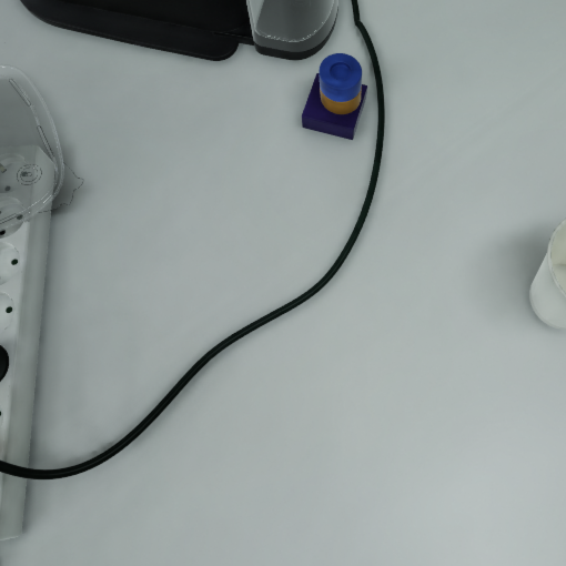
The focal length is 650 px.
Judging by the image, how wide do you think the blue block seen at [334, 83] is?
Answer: Roughly 3.8 centimetres
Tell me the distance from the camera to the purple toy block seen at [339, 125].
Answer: Roughly 63.1 centimetres
